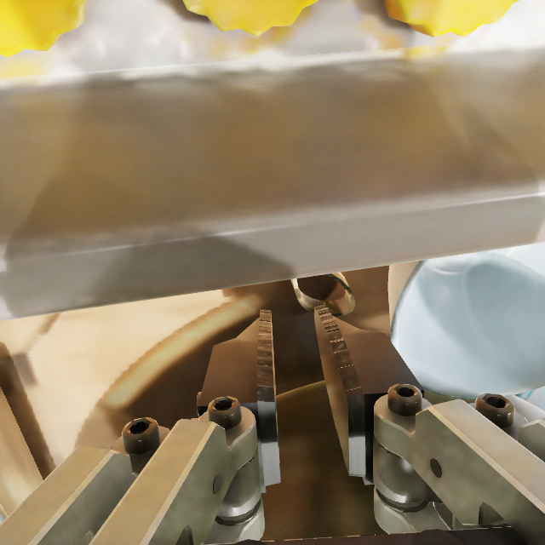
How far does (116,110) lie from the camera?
0.284 feet

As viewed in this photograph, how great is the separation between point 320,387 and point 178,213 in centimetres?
10.4

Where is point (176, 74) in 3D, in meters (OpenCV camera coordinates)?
(-0.021, -0.044, 0.094)

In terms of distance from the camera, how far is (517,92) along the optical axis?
93mm

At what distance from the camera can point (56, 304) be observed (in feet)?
0.233

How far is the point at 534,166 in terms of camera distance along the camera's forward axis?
7.8cm

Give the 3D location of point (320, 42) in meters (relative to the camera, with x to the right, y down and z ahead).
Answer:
(0.011, -0.052, 0.096)

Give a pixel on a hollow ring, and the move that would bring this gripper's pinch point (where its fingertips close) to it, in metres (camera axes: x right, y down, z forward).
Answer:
[348, 298], offset (0.020, -0.007, 0.009)

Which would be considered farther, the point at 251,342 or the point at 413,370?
the point at 413,370

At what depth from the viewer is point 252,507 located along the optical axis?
7.2 centimetres

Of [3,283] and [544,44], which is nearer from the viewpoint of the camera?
[3,283]

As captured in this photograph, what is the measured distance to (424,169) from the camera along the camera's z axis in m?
0.077

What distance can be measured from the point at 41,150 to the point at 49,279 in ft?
0.088

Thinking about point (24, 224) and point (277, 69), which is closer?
point (24, 224)

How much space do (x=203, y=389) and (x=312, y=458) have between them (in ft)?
0.170

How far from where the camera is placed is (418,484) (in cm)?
7.0

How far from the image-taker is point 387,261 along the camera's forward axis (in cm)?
7.9

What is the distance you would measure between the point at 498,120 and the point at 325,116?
0.035 m
